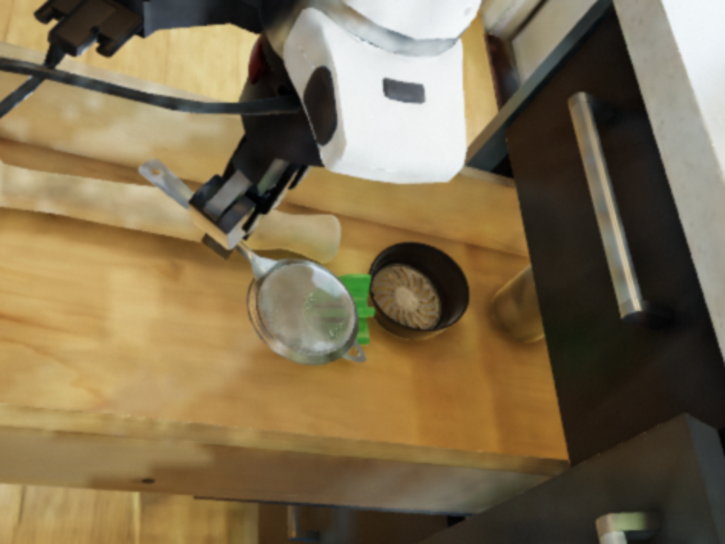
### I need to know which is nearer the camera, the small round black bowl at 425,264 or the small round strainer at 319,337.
The small round strainer.

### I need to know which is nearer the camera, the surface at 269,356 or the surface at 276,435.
The surface at 276,435.

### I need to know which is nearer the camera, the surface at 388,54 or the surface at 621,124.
The surface at 388,54.

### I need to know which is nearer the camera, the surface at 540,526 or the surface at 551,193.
The surface at 540,526.

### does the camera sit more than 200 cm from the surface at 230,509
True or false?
False.

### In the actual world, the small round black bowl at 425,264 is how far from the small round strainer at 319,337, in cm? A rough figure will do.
24 cm.

